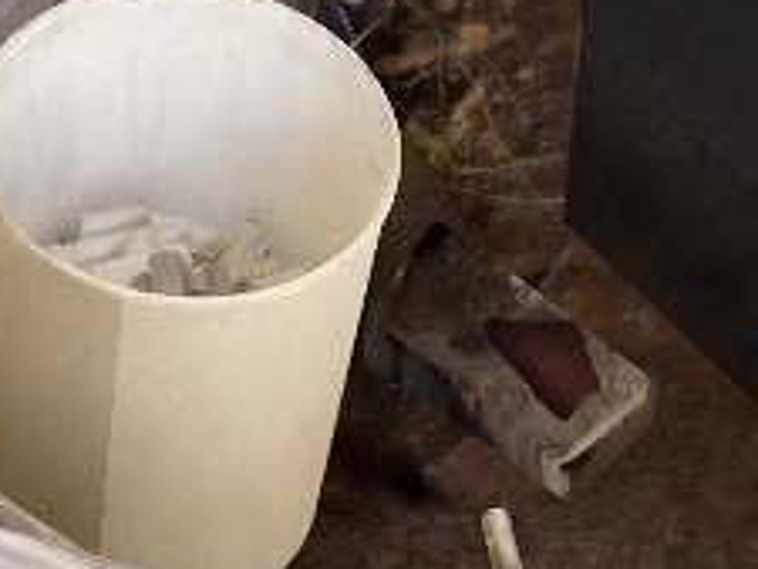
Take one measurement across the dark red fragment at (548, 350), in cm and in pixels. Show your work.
True size ≈ 5.1 cm
Edge pixels: (518, 376), (577, 327)
Apparent size = √((577 − 518)² + (376 − 327)²) = 77 px
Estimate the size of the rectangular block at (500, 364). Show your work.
True size ≈ 18.4 cm
Edge pixels: (391, 282), (619, 453)
Apparent size = √((619 − 391)² + (453 − 282)²) = 285 px
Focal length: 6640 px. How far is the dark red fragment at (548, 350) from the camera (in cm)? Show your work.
Depth = focal length × true size ÷ apparent size = 6640 × 5.1 ÷ 77 = 439.8 cm
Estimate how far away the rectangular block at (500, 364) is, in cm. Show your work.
Depth = focal length × true size ÷ apparent size = 6640 × 18.4 ÷ 285 = 428.7 cm
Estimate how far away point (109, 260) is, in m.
4.142
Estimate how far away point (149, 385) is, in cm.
395.2
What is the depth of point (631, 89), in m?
4.080
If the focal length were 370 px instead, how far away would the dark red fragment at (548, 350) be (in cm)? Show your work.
Depth = focal length × true size ÷ apparent size = 370 × 5.1 ÷ 77 = 24.5 cm
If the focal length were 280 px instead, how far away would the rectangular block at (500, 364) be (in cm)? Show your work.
Depth = focal length × true size ÷ apparent size = 280 × 18.4 ÷ 285 = 18.1 cm
